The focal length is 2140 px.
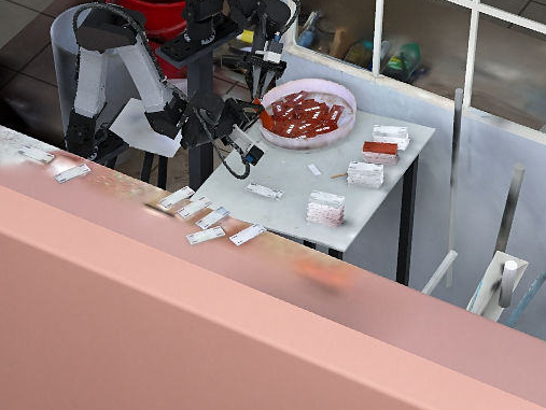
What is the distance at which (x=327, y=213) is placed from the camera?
180.84 inches

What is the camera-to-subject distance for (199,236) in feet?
14.10

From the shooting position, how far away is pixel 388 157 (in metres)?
4.75

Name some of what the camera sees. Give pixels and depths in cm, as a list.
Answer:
- white plate [254, 231]: 430.9 cm
- pink round bowl [275, 95]: 497.4 cm

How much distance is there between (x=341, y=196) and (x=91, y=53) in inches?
24.23

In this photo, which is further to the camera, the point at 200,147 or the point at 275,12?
the point at 200,147

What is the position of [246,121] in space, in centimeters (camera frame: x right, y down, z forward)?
(-5.8, -18.2, 464.5)

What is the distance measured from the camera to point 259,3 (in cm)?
484.3

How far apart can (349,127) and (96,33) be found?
0.69 metres

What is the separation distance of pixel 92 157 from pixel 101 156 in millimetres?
32

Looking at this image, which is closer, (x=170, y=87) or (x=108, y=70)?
(x=170, y=87)

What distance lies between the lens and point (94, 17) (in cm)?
449.5

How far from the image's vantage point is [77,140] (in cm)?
469.9

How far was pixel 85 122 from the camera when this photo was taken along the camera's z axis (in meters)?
4.67

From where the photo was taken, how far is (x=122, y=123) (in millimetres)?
4947

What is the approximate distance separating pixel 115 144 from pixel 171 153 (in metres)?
0.14

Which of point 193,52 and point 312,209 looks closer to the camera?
point 312,209

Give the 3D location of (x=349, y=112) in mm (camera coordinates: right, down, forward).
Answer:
(176, -213, 4920)
